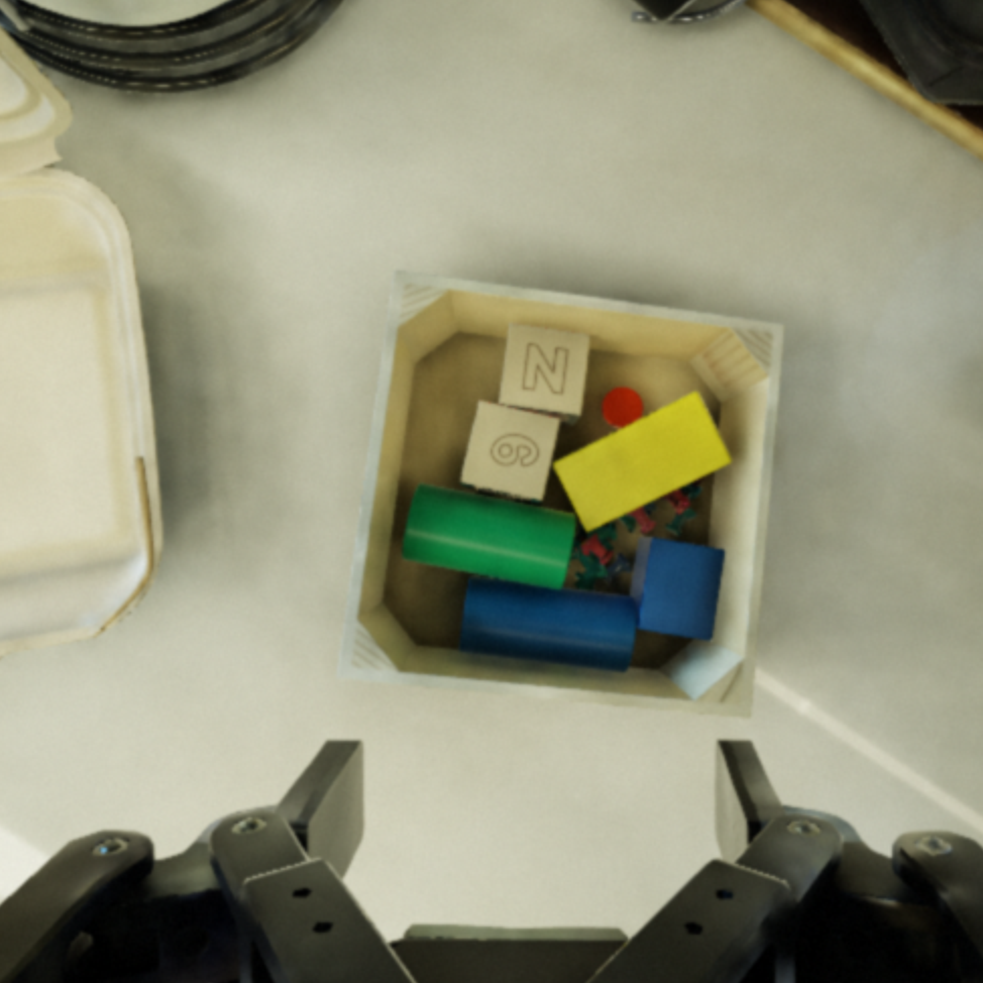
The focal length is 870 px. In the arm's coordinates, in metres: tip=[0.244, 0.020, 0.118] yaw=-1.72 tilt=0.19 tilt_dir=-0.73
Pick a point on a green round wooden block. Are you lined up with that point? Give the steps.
Green round wooden block: at (503, 545)
Going straight down, the gripper lands at: (520, 666)
Error right in the picture ≈ -0.008 m
Error up in the picture ≈ 0.046 m
Picture right, in the arm's axes = (cos(yaw), sin(yaw)) = (cos(-1.72), sin(-1.72)) = (-0.149, -0.989)
Picture up, in the arm's axes = (-sin(yaw), cos(yaw)) = (0.989, -0.149)
Move = error right × picture right + error up × picture up = -0.008 × (-0.149, -0.989) + 0.046 × (0.989, -0.149) = (0.047, 0.001) m
Target = tip + move = (0.244, 0.020) + (0.047, 0.001) = (0.291, 0.021) m
Length of the move = √(0.047² + 0.001²) = 0.047 m
Lined up (within 0.02 m)? 0.047 ≥ 0.02, so no
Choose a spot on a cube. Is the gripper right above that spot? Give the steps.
Cube: at (529, 368)
Going straight down, the gripper lands at: (520, 666)
Error right in the picture ≈ 0.001 m
Error up in the picture ≈ 0.108 m
Picture right, in the arm's axes = (cos(yaw), sin(yaw)) = (cos(-1.72), sin(-1.72)) = (-0.149, -0.989)
Picture up, in the arm's axes = (-sin(yaw), cos(yaw)) = (0.989, -0.149)
Move = error right × picture right + error up × picture up = 0.001 × (-0.149, -0.989) + 0.108 × (0.989, -0.149) = (0.107, -0.017) m
Target = tip + move = (0.244, 0.020) + (0.107, -0.017) = (0.351, 0.003) m
Length of the move = √(0.107² + (-0.017)²) = 0.108 m
Lined up (within 0.02 m)? 0.108 ≥ 0.02, so no
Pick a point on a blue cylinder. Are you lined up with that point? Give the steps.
Blue cylinder: at (586, 622)
Going straight down, the gripper lands at: (520, 666)
Error right in the picture ≈ 0.021 m
Error up in the picture ≈ 0.019 m
Picture right, in the arm's axes = (cos(yaw), sin(yaw)) = (cos(-1.72), sin(-1.72)) = (-0.149, -0.989)
Picture up, in the arm's axes = (-sin(yaw), cos(yaw)) = (0.989, -0.149)
Move = error right × picture right + error up × picture up = 0.021 × (-0.149, -0.989) + 0.019 × (0.989, -0.149) = (0.016, -0.024) m
Target = tip + move = (0.244, 0.020) + (0.016, -0.024) = (0.260, -0.004) m
Length of the move = √(0.016² + (-0.024)²) = 0.029 m
Lined up (within 0.02 m)? 0.029 ≥ 0.02, so no
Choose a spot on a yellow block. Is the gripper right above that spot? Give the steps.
Yellow block: at (600, 475)
Going straight down, the gripper lands at: (520, 666)
Error right in the picture ≈ 0.026 m
Error up in the picture ≈ 0.071 m
Picture right, in the arm's axes = (cos(yaw), sin(yaw)) = (cos(-1.72), sin(-1.72)) = (-0.149, -0.989)
Picture up, in the arm's axes = (-sin(yaw), cos(yaw)) = (0.989, -0.149)
Move = error right × picture right + error up × picture up = 0.026 × (-0.149, -0.989) + 0.071 × (0.989, -0.149) = (0.066, -0.036) m
Target = tip + move = (0.244, 0.020) + (0.066, -0.036) = (0.310, -0.016) m
Length of the move = √(0.066² + (-0.036)²) = 0.075 m
Lined up (within 0.02 m)? 0.075 ≥ 0.02, so no
